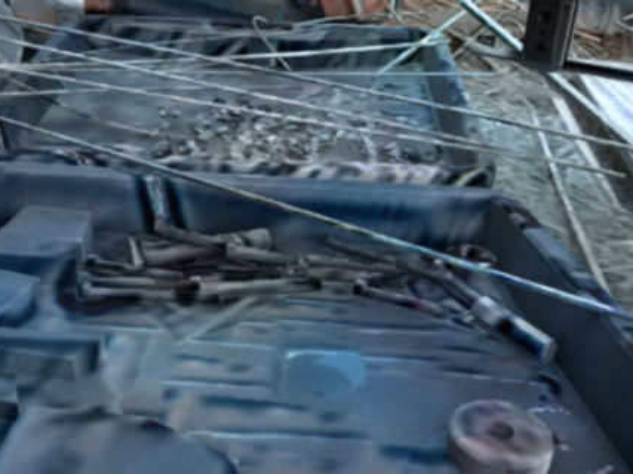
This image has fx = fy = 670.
> Between the short shiny cylinder @ column 481, row 311 and the long pale strip @ column 553, row 77, which is further from where the shot was taken?
long pale strip
> What is the distance between the camera and the spot at pixel column 135, row 52? Answer in cm.
56.6
> is the spot at pixel column 418, row 320 nearer to camera compared to the spot at pixel column 359, row 375
no
> How much is the distance from the long pale strip @ column 553, row 77 to the short shiny cylinder @ column 481, row 311? Answer in cm.
25.7
> Distance from camera: which is greater, the spot at pixel column 411, row 280 or the spot at pixel column 371, row 374?
spot at pixel column 411, row 280
> Range to the spot at pixel column 251, row 280? Answer in cm.
29.8
> Camera-to-spot at pixel column 194, row 302 range? Answer in cm.
28.5
